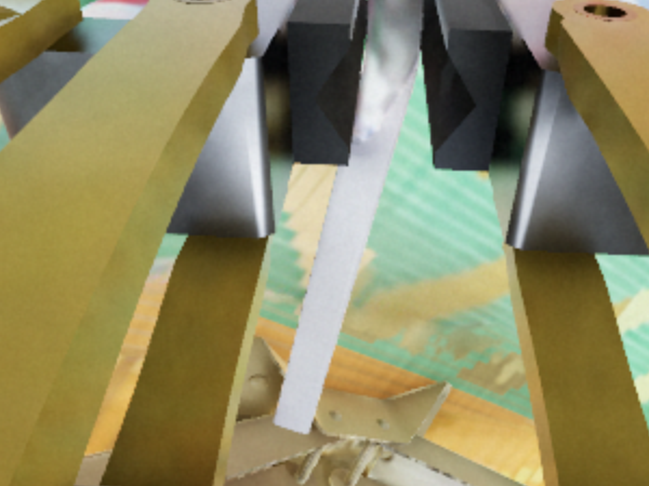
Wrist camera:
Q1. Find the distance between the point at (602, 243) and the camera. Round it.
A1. 0.06 m.

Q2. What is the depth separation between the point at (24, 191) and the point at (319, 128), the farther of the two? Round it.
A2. 0.04 m.

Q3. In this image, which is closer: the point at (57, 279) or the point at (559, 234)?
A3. The point at (57, 279).

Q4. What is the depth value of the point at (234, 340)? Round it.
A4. 0.05 m.

